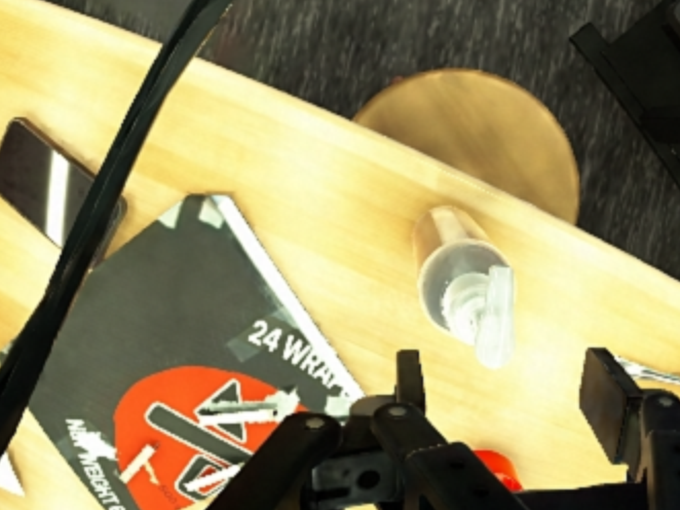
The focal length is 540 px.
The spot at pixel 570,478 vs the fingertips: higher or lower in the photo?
In the photo, the spot at pixel 570,478 appears lower than the fingertips.
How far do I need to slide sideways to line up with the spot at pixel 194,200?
18.5 centimetres left.
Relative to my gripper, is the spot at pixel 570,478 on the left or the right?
I'd say right.
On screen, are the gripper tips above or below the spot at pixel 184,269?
The gripper tips appear below the spot at pixel 184,269 in the shot.
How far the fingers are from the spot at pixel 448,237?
My estimate: 10.9 centimetres.
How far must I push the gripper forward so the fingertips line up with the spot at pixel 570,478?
Roughly 22.5 centimetres.
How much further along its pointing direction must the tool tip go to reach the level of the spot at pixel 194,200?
22.2 centimetres along the approach axis.
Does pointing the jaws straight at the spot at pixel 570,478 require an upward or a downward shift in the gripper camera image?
Down from the camera's view.
